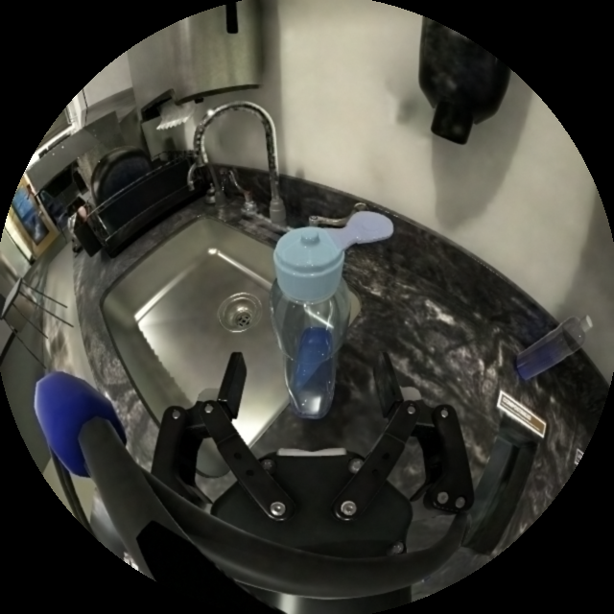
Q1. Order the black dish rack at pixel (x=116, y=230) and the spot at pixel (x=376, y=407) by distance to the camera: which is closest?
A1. That would be the spot at pixel (x=376, y=407).

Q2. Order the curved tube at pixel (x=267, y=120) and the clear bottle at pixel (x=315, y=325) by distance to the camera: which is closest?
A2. That would be the clear bottle.

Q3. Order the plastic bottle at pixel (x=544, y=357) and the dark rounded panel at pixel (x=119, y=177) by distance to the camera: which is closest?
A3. That would be the plastic bottle.

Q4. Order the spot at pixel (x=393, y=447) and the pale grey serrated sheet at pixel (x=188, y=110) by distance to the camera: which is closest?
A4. That would be the spot at pixel (x=393, y=447).

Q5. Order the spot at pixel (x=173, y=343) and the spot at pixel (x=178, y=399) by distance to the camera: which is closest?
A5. That would be the spot at pixel (x=178, y=399).

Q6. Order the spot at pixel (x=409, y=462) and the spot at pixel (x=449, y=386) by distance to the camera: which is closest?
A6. That would be the spot at pixel (x=409, y=462).

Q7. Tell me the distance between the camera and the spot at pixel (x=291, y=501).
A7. About 5.6 cm from the camera.

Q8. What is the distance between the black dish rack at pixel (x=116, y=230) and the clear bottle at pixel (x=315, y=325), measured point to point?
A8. Somewhere around 67.6 cm.

